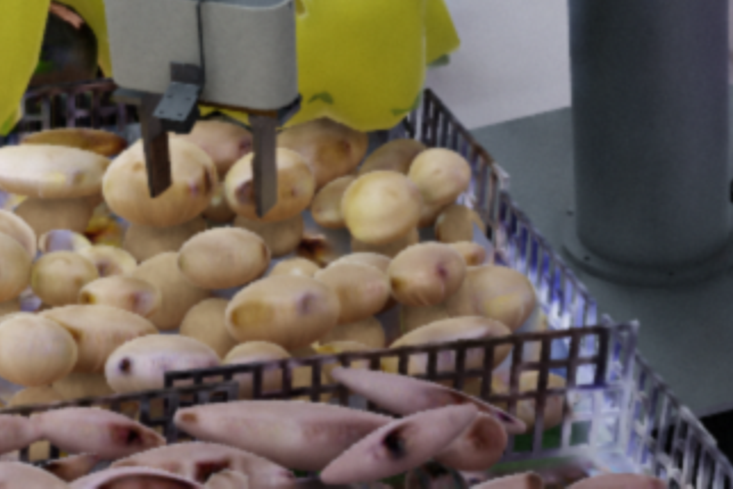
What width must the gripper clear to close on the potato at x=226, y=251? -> Width-wise, the potato at x=226, y=251 comes in at 5 centimetres.
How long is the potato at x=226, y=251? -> The object referred to as the potato at x=226, y=251 is roughly 7 centimetres long.
